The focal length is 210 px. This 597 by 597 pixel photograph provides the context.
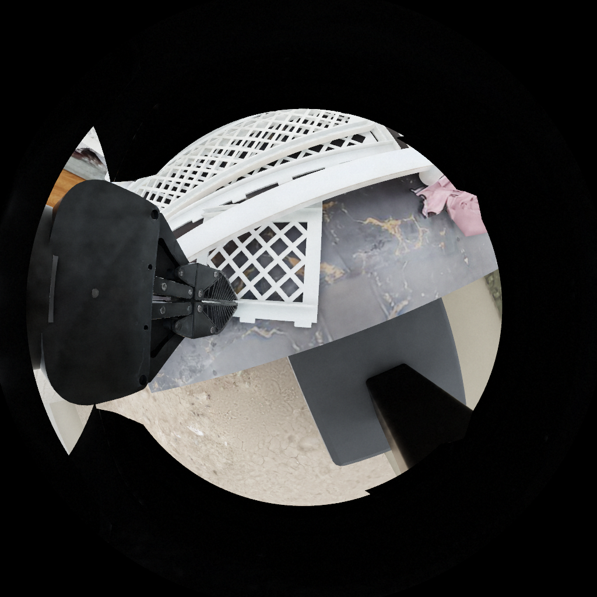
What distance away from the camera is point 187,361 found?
0.204m

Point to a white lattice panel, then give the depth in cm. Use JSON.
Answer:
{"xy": [296, 146], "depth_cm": 18.4}

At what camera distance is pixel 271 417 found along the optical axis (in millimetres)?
917

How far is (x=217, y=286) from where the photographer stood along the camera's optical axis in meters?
0.156

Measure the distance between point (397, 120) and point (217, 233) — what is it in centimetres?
17.0

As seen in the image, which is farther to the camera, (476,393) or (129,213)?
(476,393)

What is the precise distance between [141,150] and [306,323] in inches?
7.05

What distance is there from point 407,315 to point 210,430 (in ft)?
3.653

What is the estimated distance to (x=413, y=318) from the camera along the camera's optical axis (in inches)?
24.36

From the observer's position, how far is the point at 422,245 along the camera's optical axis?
178 millimetres

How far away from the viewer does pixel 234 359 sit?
0.197 meters

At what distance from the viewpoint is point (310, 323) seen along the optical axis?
0.185 meters

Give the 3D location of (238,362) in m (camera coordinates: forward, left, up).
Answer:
(0.196, 0.058, -0.062)

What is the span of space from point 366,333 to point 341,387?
0.192 m

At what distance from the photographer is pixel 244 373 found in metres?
0.956

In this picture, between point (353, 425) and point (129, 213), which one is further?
point (353, 425)

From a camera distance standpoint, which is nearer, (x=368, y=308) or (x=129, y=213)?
(x=129, y=213)

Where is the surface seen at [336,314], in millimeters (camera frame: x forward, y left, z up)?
(186, -33, -14)
